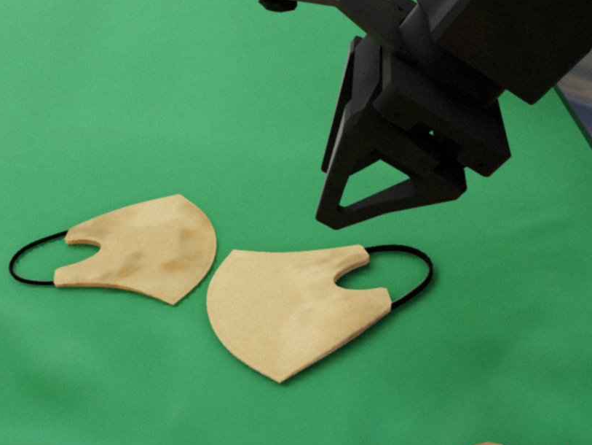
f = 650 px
(1) Please report how much more distance separates the camera from the tan mask at (166, 267) than from pixel (473, 126). Round it.
Solution: roughly 18 cm
(2) Depth of pixel (256, 391) from the viewer? Round it.
Solution: roughly 39 cm
(3) Is pixel (580, 324) farther from the camera than pixel (376, 102)?
Solution: yes
(4) how far apart the tan mask at (166, 267) and pixel (159, 200)
Round it.
Solution: roughly 8 cm
(5) Quick one: pixel (159, 200) or pixel (534, 420), which is farther out from the camera?
Solution: pixel (159, 200)
